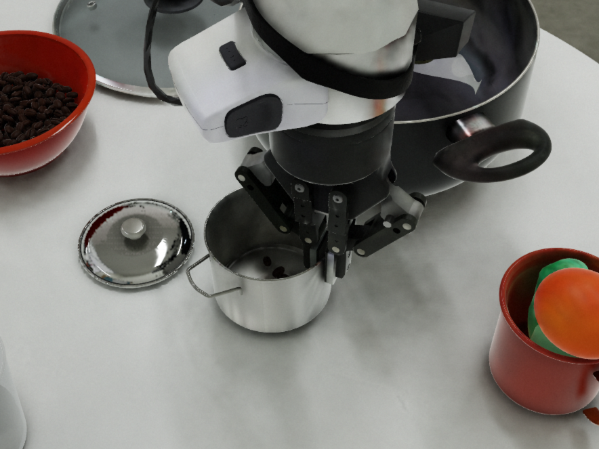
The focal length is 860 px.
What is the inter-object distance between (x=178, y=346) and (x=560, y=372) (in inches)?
10.56

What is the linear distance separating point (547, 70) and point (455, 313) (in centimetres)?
30.9

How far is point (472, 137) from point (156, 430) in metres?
0.299

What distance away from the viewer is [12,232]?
0.700m

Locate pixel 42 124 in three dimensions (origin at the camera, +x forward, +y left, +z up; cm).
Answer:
(74.1, 22.0, 8.5)

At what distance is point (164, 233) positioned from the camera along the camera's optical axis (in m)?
0.683

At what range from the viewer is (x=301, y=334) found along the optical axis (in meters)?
0.634

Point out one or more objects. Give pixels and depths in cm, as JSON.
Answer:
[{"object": "orange ball", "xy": [597, 311], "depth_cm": 49.8}]

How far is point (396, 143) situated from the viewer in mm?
633

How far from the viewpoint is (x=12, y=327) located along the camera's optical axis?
2.097 ft

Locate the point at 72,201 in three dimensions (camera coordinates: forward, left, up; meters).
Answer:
(0.723, 0.190, 0.019)

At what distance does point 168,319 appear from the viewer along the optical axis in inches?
25.30

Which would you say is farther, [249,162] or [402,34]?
[249,162]

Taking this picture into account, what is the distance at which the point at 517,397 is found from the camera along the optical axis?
1.922 ft

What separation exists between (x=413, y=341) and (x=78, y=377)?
24.4 centimetres

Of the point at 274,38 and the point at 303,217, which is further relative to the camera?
the point at 303,217

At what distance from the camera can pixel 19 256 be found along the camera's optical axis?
2.244 ft

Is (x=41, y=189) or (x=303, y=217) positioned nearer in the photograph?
(x=303, y=217)
